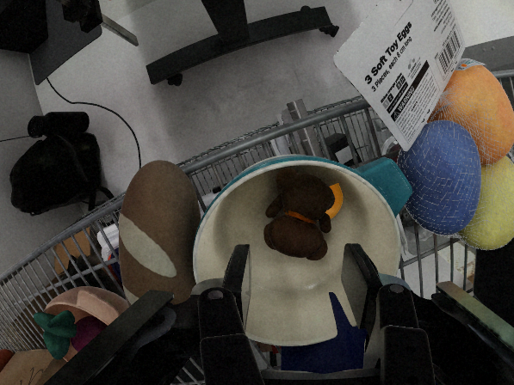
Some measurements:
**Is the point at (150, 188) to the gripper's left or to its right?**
left

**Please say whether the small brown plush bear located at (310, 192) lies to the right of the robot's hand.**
Yep

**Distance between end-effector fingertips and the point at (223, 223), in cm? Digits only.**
8.5

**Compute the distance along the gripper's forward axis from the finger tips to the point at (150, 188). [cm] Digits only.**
1.9

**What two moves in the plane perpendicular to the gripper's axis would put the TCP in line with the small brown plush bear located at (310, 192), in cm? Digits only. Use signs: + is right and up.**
(1.1, 2.2)

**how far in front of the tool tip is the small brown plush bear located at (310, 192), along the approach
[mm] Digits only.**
44

